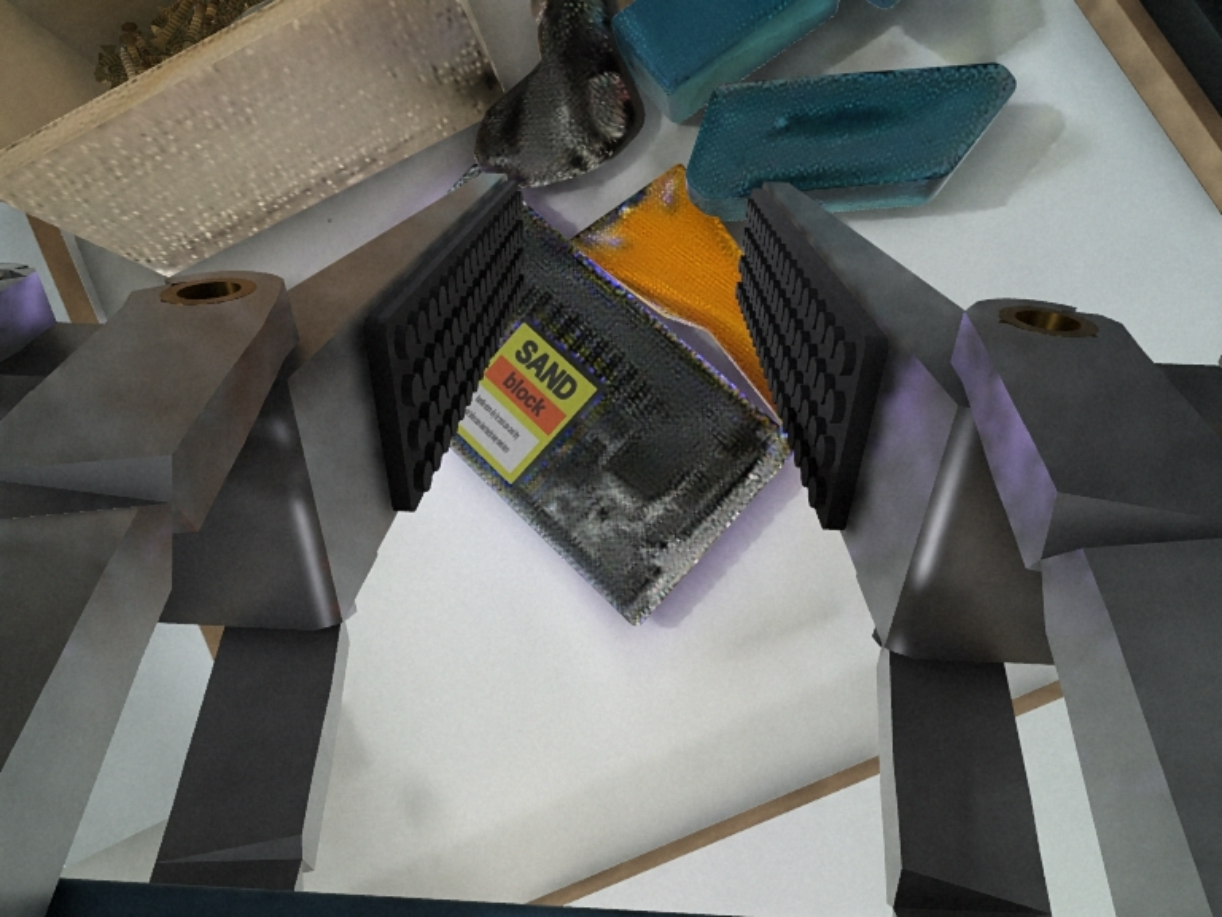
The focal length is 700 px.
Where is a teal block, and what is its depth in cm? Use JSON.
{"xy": [761, 131], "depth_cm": 24.2}
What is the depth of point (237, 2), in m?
0.279
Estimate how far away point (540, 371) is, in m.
0.260
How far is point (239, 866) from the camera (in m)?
0.042
